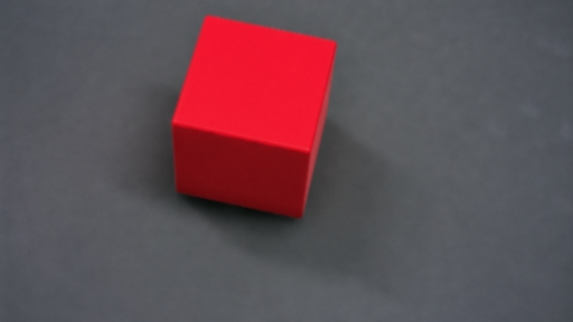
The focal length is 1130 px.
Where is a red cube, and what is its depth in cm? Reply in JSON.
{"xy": [221, 128], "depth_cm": 28.8}
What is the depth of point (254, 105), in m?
0.292
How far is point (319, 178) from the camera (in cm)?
32.5
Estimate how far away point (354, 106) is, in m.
0.338
